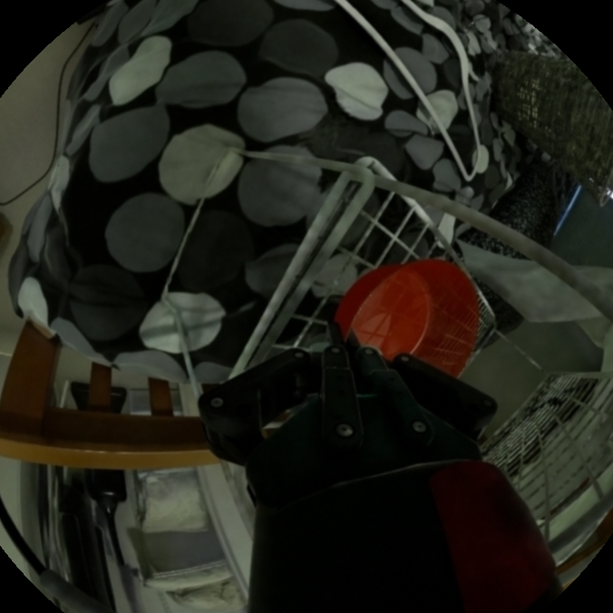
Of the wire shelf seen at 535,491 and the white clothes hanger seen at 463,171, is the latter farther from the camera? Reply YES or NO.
YES
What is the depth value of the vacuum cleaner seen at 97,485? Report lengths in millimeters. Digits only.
861
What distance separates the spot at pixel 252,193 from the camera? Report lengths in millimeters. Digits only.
257
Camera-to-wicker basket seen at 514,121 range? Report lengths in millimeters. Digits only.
302
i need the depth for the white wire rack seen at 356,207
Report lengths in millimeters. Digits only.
119
